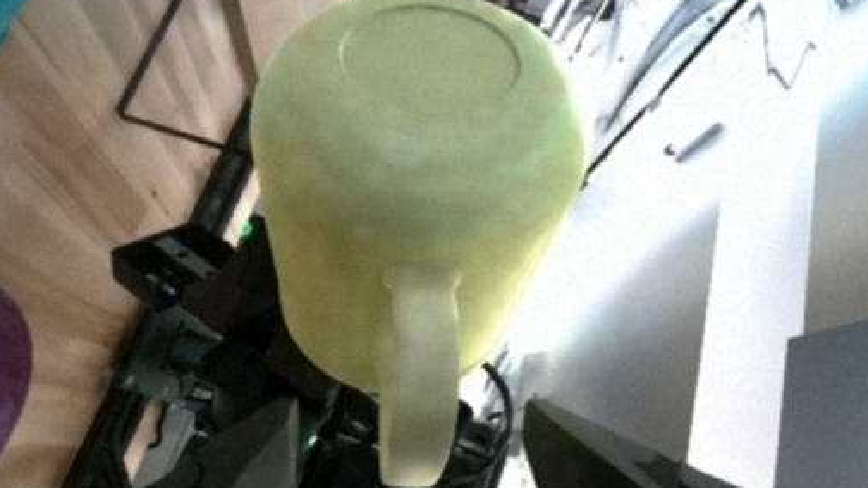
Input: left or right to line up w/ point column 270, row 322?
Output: left
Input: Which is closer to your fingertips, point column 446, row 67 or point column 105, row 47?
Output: point column 446, row 67
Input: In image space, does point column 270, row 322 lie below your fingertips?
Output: no
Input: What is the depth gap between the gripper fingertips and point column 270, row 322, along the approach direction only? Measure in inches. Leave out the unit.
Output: 4.4
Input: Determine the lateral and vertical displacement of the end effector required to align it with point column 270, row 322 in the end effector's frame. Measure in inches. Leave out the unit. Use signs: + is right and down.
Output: (-2.1, 0.5)
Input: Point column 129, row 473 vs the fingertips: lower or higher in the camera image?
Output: lower
